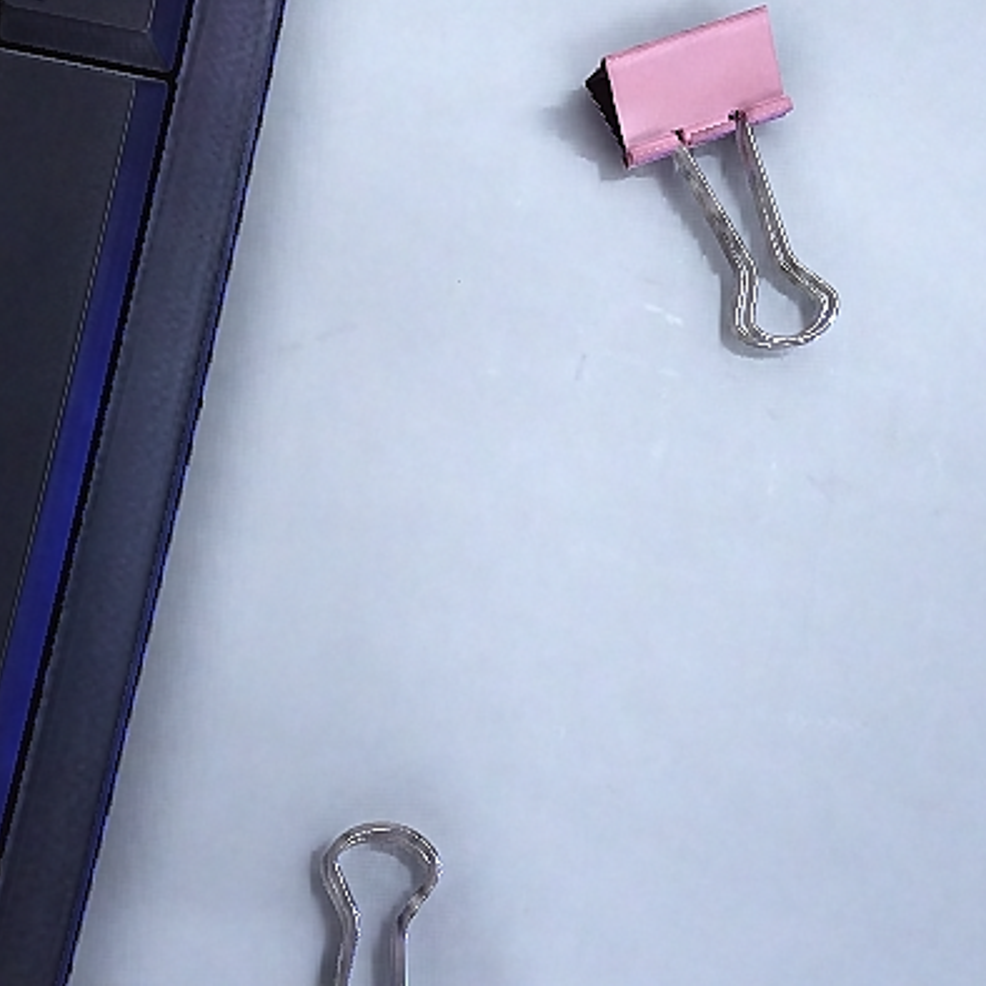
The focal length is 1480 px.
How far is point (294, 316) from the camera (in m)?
0.207
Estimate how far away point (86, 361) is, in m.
0.181
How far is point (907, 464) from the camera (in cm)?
20.5
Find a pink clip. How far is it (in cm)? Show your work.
Position in the image: (646, 76)
Endpoints: (673, 35), (771, 350)
Size in the image = sqrt((771 - 673)**2 + (350 - 35)**2) = 330 px
True size ~ 4.7 cm
Distance from the camera = focal length * true size / size in the image = 1480 * 4.7 / 330 = 21.1 cm
